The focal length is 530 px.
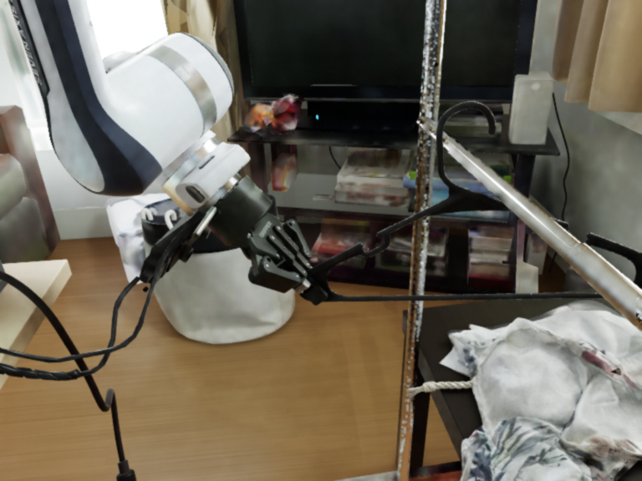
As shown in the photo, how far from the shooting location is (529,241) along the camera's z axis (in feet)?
6.389

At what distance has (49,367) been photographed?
1.631 m

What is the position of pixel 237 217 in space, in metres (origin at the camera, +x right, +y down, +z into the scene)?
(-0.093, -0.026, 0.587)

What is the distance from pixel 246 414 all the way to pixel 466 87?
3.945 ft

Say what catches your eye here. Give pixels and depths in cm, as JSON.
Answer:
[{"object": "clothes rack", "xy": [628, 290], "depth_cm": 34.8}, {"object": "black empty hanger", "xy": [472, 202], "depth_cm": 55.4}, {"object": "rope cord", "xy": [459, 386], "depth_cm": 84.9}]

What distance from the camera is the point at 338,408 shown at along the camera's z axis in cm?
143.2

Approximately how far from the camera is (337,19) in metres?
1.732

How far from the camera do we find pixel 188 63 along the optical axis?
1.580 ft

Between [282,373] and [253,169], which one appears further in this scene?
[253,169]

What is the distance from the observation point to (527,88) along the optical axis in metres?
1.565

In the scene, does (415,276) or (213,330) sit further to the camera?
(213,330)

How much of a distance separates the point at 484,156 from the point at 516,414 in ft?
3.942

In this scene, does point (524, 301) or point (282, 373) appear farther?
point (282, 373)

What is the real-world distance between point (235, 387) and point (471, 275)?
0.904m

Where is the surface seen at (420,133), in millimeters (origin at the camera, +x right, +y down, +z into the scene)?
(141, -153, 752)

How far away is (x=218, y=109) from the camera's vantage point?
514 millimetres

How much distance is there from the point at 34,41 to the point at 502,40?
150.6 centimetres

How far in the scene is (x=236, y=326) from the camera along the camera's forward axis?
1.658 metres
